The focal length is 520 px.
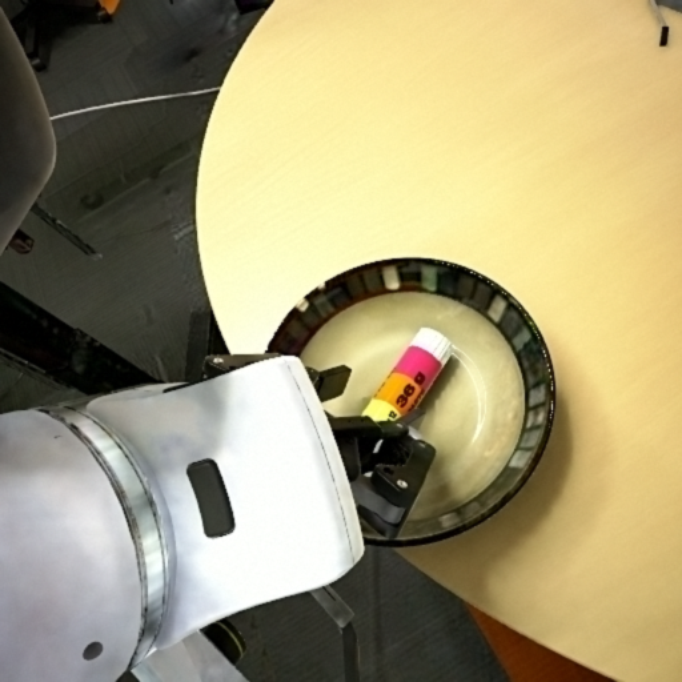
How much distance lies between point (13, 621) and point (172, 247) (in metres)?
1.526

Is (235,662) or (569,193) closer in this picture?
(235,662)

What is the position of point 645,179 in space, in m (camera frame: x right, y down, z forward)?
(0.253, -0.135, 0.431)

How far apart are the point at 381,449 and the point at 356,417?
3.4cm

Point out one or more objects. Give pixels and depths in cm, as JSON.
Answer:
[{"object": "glue stick", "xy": [420, 350], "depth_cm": 36.6}]

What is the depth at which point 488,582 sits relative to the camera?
0.331m

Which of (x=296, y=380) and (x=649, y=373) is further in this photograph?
(x=649, y=373)

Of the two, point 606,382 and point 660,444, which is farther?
point 606,382

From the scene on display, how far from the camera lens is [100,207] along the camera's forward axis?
1.694 metres

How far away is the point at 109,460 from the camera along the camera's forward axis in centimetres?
14.4

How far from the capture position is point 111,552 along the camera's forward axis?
0.434ft

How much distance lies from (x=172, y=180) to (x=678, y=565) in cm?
167.7

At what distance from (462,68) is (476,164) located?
0.440 feet

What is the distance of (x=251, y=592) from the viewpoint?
0.142m

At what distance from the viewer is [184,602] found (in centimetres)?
14.7

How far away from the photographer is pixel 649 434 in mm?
346

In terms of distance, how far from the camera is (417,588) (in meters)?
0.993

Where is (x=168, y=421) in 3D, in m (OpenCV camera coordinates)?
(-0.049, 0.023, 0.148)
